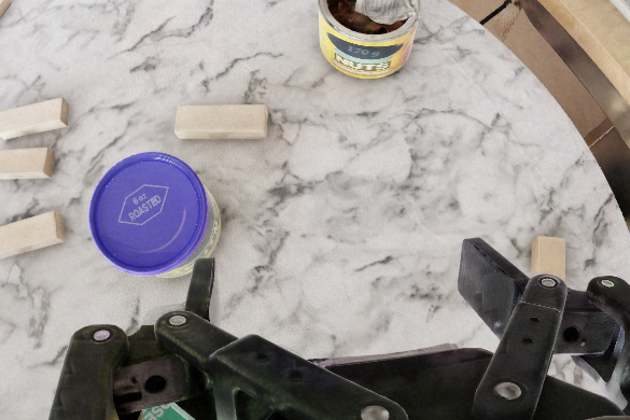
Question: How far do you have to raise or lower the gripper, in its own frame, to point straight at point column 386, row 114?
Answer: up: 0.022 metres

Question: in gripper-cam coordinates, is point column 37, row 376 an up move or a down move?
Answer: down

Question: How distant is the blue lid at column 125, row 214 from the gripper fingertips?
Answer: roughly 0.191 metres

